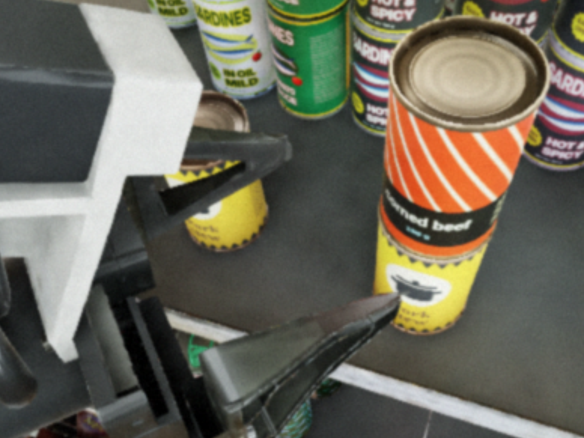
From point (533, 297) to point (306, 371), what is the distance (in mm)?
191

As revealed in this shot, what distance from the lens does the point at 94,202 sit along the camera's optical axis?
138 millimetres

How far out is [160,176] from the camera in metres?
0.416

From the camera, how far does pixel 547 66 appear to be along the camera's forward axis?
20.2 centimetres

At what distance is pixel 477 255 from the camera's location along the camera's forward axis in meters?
0.274

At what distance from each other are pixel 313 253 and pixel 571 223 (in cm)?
15.9

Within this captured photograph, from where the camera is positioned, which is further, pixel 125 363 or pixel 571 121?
pixel 571 121

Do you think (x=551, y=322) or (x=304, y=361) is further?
(x=551, y=322)

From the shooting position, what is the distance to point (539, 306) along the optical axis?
341 millimetres

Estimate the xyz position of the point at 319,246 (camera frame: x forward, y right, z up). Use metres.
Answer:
(0.375, 0.017, -0.017)

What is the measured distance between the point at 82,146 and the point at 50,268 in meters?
0.045

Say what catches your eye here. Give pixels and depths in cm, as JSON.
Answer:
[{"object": "green sardine can", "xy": [322, 86], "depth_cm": 40.6}, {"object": "red orange corned beef can", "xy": [456, 158], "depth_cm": 20.6}]

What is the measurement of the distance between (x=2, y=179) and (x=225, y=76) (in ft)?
1.054

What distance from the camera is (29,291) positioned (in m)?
0.178

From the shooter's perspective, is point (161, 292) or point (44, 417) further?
point (161, 292)

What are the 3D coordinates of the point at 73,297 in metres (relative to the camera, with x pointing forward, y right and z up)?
(0.153, -0.056, -0.020)

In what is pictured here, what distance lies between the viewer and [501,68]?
0.686 feet

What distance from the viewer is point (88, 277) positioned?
15.2 cm
